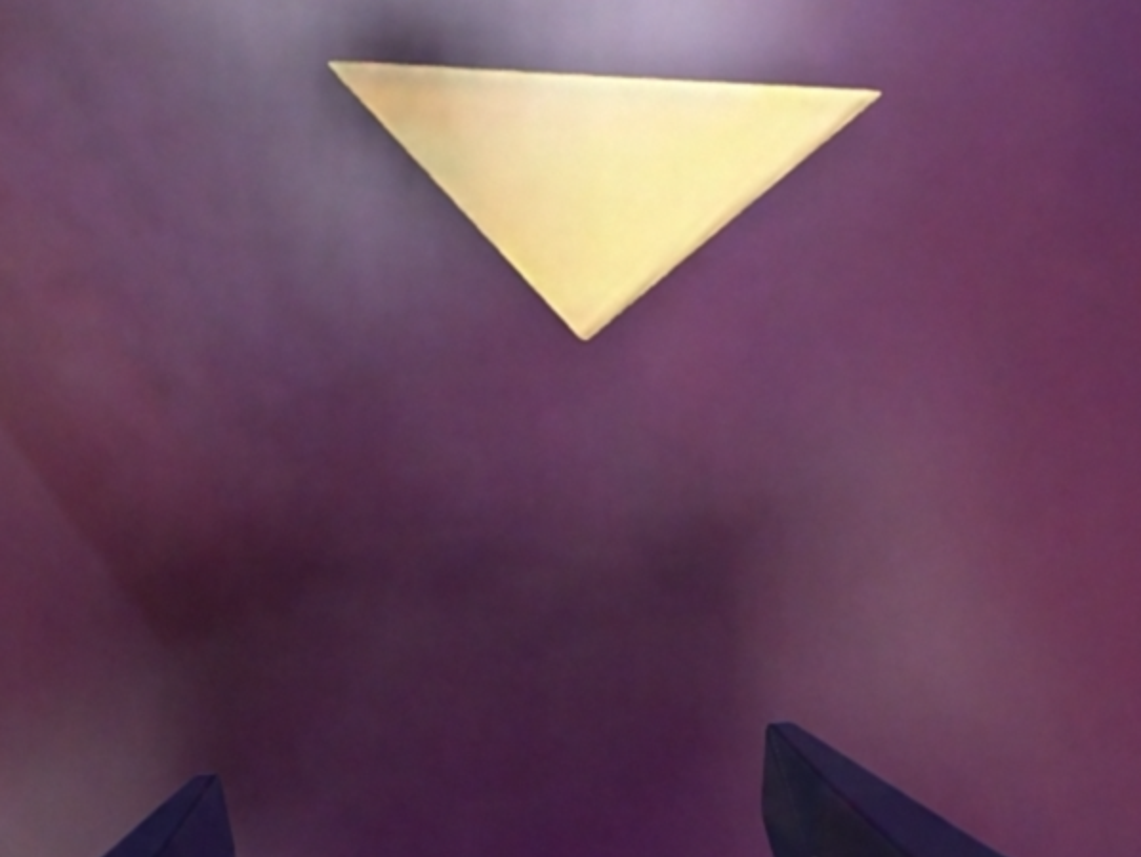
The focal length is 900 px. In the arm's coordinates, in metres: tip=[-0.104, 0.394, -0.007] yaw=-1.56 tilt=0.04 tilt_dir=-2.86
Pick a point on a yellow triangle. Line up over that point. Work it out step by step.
Yellow triangle: at (605, 155)
Where the gripper would land: (477, 602)
Gap right in the image ≈ 0.021 m
Gap up in the image ≈ 0.069 m
Image right, in the arm's axes = (cos(yaw), sin(yaw)) = (cos(-1.56), sin(-1.56)) = (0.011, -1.000)
Image up, in the arm's axes = (-sin(yaw), cos(yaw)) = (1.000, 0.011)
Move = gap right · image right + gap up · image up = 0.021 · (0.011, -1.000) + 0.069 · (1.000, 0.011) = (0.069, -0.020) m
Goal = tip + move = (-0.104, 0.394) + (0.069, -0.020) = (-0.035, 0.374) m
Distance to move = √(0.069² + (-0.020)²) = 0.072 m
Already lined up (within 0.02 m)? 0.072 ≥ 0.02, so no
